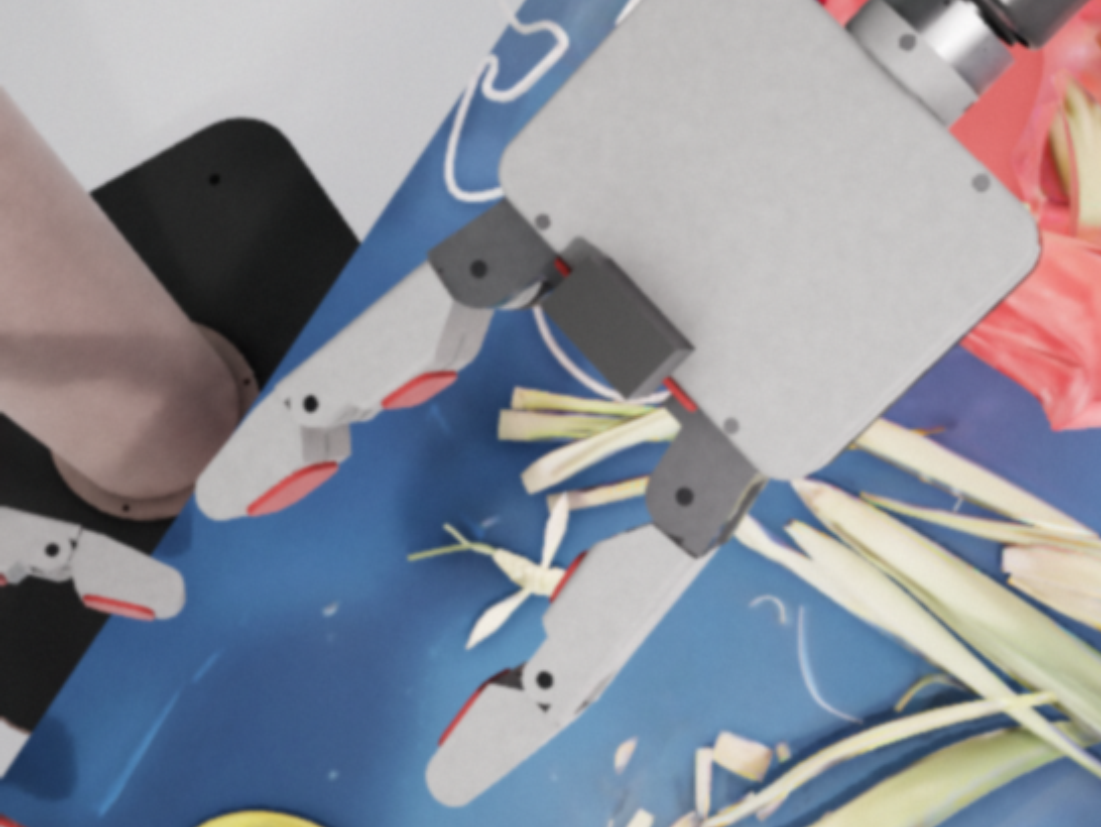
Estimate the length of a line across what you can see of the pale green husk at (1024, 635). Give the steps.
Physical size ≈ 3.4 cm
Opposite edges: (1001, 669), (1040, 613)
Apparent size = sqrt((1040 - 1001)^2 + (669 - 613)^2) = 68 px
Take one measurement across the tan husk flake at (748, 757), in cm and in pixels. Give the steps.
Physical size ≈ 2.8 cm
Opposite edges: (714, 744), (768, 765)
Apparent size = sqrt((768 - 714)^2 + (765 - 744)^2) = 58 px
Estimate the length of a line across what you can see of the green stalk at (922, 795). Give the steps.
Physical size ≈ 2.9 cm
Opposite edges: (906, 766), (938, 822)
Apparent size = sqrt((938 - 906)^2 + (822 - 766)^2) = 64 px
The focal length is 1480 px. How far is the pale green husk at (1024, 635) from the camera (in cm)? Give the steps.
Depth = focal length * physical size / apparent size = 1480 * 3.4 / 68 = 74.0 cm
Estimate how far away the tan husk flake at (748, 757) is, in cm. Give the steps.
Depth = focal length * physical size / apparent size = 1480 * 2.8 / 58 = 71.4 cm
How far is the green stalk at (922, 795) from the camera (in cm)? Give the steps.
Depth = focal length * physical size / apparent size = 1480 * 2.9 / 64 = 67.1 cm
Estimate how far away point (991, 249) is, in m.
0.435
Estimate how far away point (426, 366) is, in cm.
49.3
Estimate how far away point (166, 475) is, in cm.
128.3
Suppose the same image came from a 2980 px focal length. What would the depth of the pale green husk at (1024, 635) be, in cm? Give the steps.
Depth = focal length * physical size / apparent size = 2980 * 3.4 / 68 = 149.0 cm
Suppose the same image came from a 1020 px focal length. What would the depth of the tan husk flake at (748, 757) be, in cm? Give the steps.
Depth = focal length * physical size / apparent size = 1020 * 2.8 / 58 = 49.2 cm
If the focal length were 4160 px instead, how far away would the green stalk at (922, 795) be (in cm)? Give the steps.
Depth = focal length * physical size / apparent size = 4160 * 2.9 / 64 = 188.5 cm
